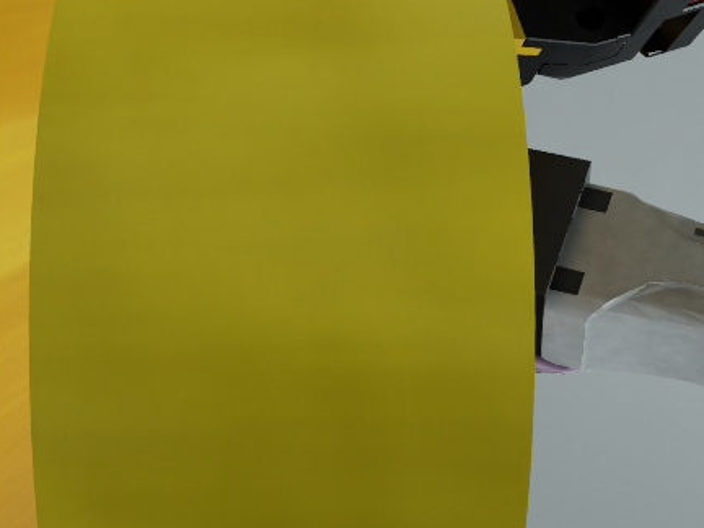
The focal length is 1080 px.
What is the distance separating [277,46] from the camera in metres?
0.10

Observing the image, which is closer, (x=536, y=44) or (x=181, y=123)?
(x=181, y=123)

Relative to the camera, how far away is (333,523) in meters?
0.10

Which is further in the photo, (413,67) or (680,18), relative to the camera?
(680,18)

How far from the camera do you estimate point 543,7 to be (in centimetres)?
21.6

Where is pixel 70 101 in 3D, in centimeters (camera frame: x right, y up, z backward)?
(-2.6, 1.5, -9.9)

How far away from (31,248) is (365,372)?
3.2cm

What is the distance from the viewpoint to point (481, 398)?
9.8 centimetres

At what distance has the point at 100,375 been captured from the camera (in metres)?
0.10

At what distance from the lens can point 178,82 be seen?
0.331ft

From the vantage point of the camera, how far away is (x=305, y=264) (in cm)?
9.6

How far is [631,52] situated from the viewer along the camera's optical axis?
0.747 feet

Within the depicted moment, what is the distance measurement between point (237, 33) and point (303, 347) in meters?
0.03

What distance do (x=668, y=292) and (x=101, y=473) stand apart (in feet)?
1.12

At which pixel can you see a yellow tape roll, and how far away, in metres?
(316,305), 0.096 metres

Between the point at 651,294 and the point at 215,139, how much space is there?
1.092 ft

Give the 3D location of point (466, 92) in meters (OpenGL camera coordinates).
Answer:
(0.011, 0.016, -0.102)
